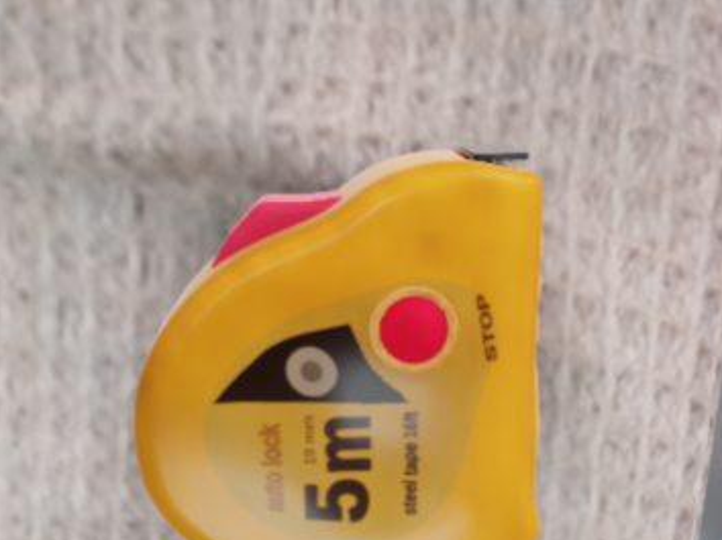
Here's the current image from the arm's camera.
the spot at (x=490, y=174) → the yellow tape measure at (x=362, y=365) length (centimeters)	3.5
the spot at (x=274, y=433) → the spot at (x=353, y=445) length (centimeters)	1.3
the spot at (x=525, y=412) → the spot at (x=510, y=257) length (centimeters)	2.5
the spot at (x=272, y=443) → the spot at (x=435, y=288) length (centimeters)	3.5
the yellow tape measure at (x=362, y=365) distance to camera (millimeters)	187
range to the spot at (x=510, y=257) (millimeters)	186
